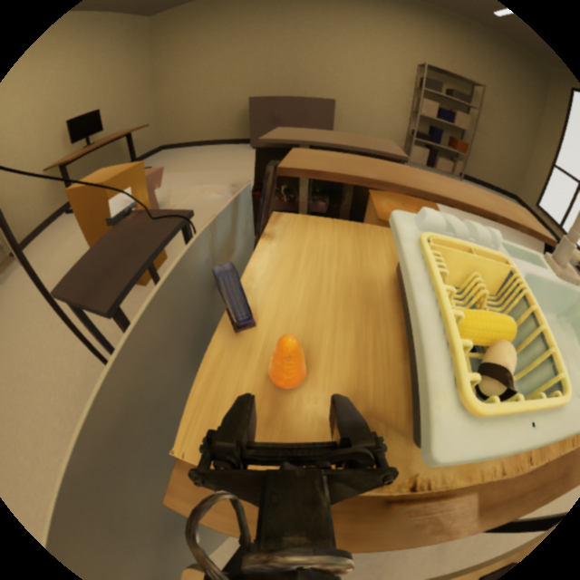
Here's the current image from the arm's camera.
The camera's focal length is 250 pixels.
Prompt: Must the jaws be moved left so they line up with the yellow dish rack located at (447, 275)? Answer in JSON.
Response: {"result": false}

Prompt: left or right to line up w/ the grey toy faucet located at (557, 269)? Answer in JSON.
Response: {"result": "right"}

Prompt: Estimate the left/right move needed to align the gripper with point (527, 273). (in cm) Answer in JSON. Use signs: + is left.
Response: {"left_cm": -28.4}

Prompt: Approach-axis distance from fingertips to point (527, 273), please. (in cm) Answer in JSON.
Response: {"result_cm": 6.2}

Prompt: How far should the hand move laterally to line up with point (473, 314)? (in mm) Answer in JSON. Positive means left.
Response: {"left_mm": -156}

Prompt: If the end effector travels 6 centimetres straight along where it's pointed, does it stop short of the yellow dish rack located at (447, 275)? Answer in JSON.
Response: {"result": false}

